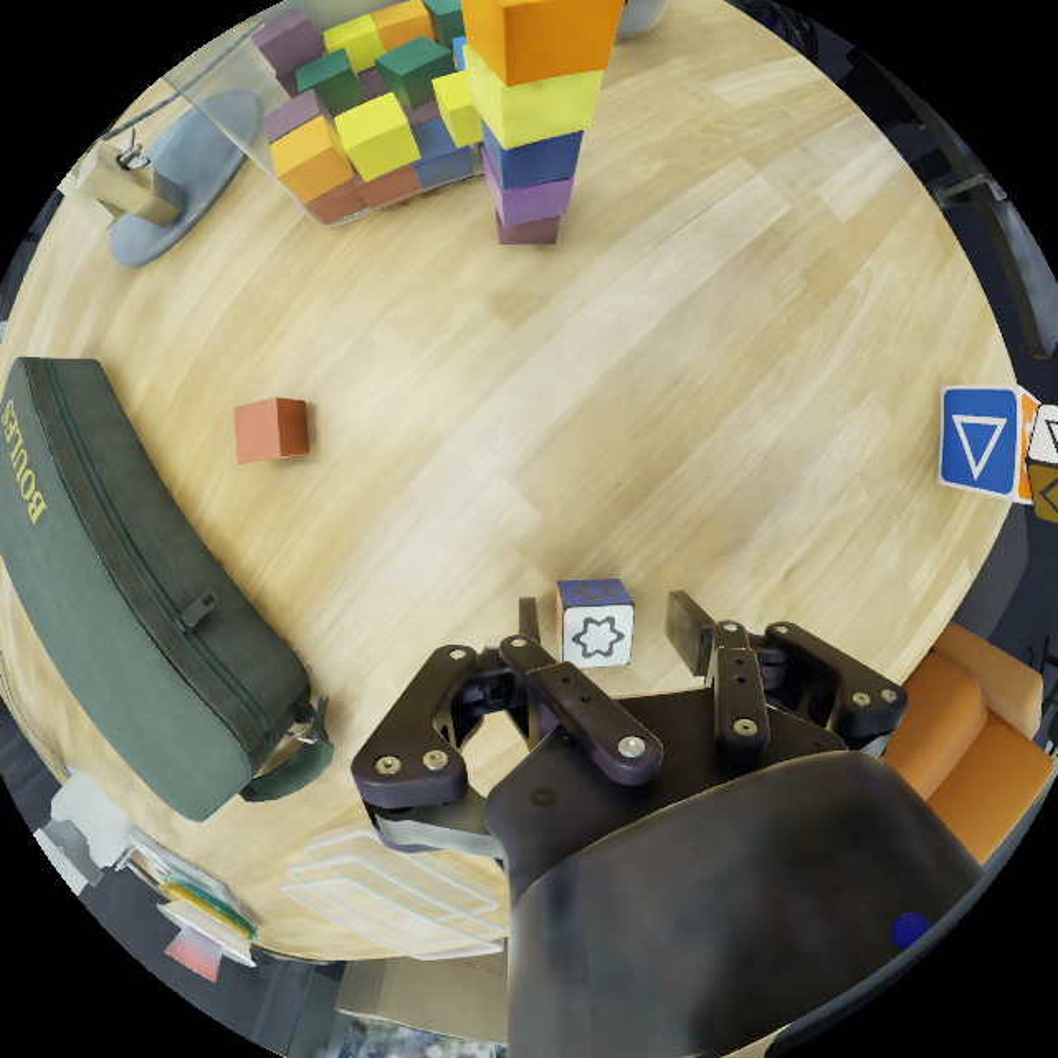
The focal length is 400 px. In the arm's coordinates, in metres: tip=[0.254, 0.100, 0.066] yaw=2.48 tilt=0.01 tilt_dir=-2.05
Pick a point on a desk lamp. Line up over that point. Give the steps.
Desk lamp: pixel (194, 222)
Going straight down, the gripper lands at: (596, 599)
Offset right in the picture ≈ -0.228 m
Offset up in the picture ≈ 0.227 m
Picture right, in the arm's axes = (cos(yaw), sin(yaw)) = (cos(2.48), sin(2.48)) = (-0.789, 0.614)
Picture up, in the arm's axes = (-sin(yaw), cos(yaw)) = (-0.614, -0.789)
Move = offset right * picture right + offset up * picture up = -0.228 * (-0.789, 0.614) + 0.227 * (-0.614, -0.789) = (0.041, -0.319) m
Goal = tip + move = (0.254, 0.100) + (0.041, -0.319) = (0.295, -0.219) m
Distance to move = sqrt(0.041^2 + (-0.319)^2) = 0.322 m
Lined up to begin with (within 0.02 m)? 0.322 >= 0.02, so no
